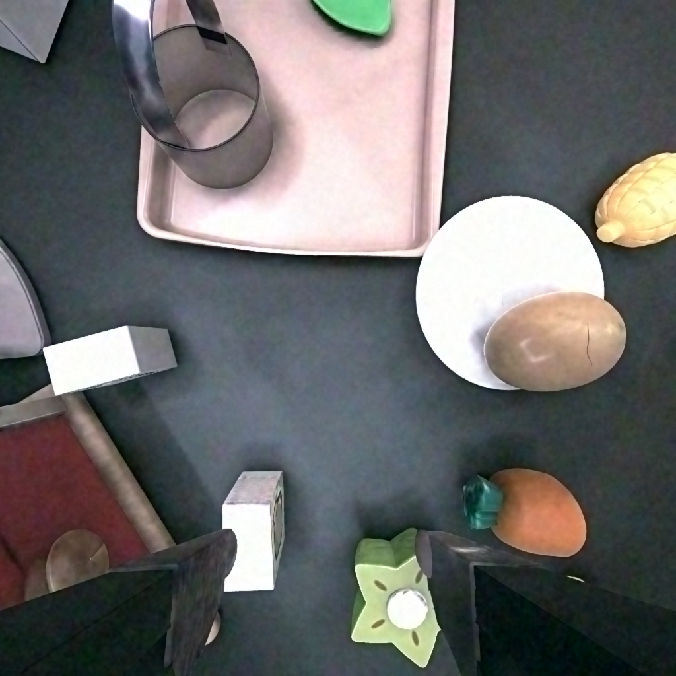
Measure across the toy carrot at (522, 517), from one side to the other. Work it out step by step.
Real span ≈ 3.5 cm
Edges: (515, 547), (535, 470)
Span in pixels = √((535 - 515)² + (547 - 470)²) = 80 px
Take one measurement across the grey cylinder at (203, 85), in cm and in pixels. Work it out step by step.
Real span ≈ 5.5 cm
Edges: (132, 105), (256, 71)
Span in pixels = √((256 - 132)² + (105 - 71)²) = 129 px
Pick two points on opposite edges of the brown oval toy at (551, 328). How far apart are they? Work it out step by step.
Real span ≈ 4.2 cm
Edges: (544, 294), (565, 389)
Span in pixels = √((565 - 544)² + (389 - 294)²) = 97 px
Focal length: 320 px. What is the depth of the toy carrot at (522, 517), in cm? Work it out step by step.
Distance = focal length × real span / span in pixels = 320 × 3.5 / 80 = 14.0 cm
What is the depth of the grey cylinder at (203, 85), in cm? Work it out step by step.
Distance = focal length × real span / span in pixels = 320 × 5.5 / 129 = 13.6 cm
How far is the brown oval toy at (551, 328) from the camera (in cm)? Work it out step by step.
Distance = focal length × real span / span in pixels = 320 × 4.2 / 97 = 13.9 cm
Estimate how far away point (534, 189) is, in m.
0.175
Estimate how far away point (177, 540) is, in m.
0.169
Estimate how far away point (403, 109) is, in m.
0.172
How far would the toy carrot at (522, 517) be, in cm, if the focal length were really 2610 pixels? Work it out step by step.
Distance = focal length × real span / span in pixels = 2610 × 3.5 / 80 = 114.2 cm
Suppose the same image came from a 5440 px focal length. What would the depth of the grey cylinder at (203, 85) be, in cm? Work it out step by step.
Distance = focal length × real span / span in pixels = 5440 × 5.5 / 129 = 231.9 cm
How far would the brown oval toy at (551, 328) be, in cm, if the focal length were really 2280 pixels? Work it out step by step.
Distance = focal length × real span / span in pixels = 2280 × 4.2 / 97 = 98.7 cm
